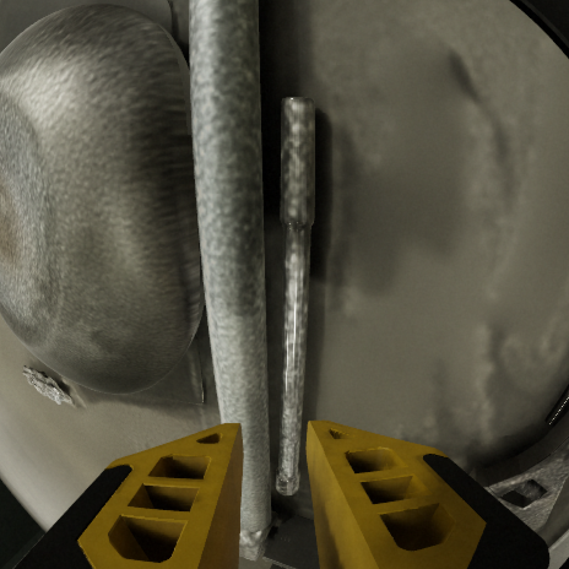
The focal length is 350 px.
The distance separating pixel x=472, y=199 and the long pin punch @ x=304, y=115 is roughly 0.061 meters.
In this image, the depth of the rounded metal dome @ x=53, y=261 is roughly 0.116 meters.
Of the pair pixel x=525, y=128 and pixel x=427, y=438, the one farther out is pixel x=427, y=438.
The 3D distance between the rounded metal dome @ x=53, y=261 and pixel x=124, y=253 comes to 0.033 meters.
